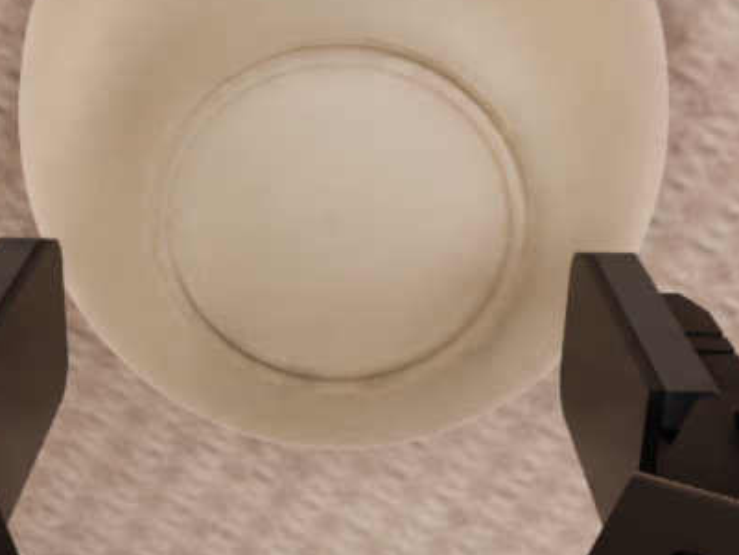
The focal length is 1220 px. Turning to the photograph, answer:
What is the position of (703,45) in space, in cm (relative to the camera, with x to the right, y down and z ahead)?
(5.8, -4.1, 21.7)

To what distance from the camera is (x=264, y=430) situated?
0.19 metres

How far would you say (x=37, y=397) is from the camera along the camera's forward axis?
140 mm

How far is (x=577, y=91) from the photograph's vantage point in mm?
169

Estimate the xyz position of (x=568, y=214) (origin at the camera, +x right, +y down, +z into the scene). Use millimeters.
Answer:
(28, -9, 174)

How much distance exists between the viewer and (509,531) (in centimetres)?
25.9

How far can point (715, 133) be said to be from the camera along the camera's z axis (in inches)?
8.82

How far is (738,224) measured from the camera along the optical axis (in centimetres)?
23.1

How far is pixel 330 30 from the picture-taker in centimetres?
16.1

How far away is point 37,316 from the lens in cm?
13.9

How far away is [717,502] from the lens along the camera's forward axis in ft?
0.29
